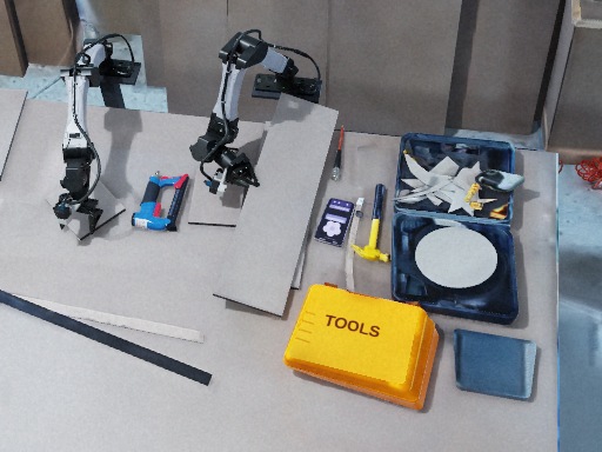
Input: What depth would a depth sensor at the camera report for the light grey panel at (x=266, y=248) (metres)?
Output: 2.71 m
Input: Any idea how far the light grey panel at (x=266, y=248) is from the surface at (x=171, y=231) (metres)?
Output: 0.31 m
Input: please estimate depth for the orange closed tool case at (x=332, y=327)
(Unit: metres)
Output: 2.51 m
